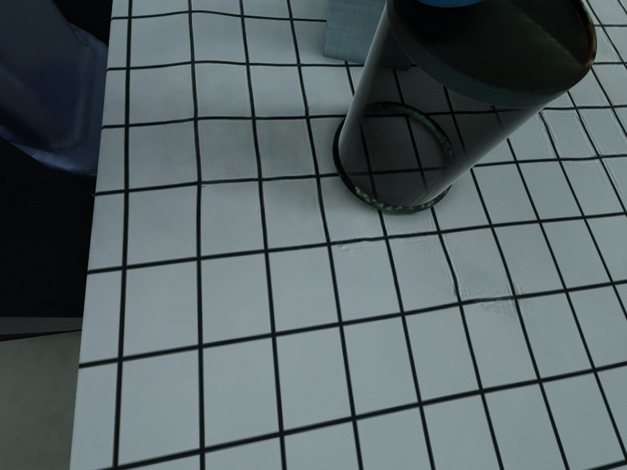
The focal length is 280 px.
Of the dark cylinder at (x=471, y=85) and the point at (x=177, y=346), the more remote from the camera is the point at (x=177, y=346).
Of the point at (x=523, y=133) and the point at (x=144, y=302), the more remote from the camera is the point at (x=523, y=133).
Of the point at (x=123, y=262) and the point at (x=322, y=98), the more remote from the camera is the point at (x=322, y=98).
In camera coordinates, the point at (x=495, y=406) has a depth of 6 inches.
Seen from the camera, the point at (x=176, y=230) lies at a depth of 6 inches.
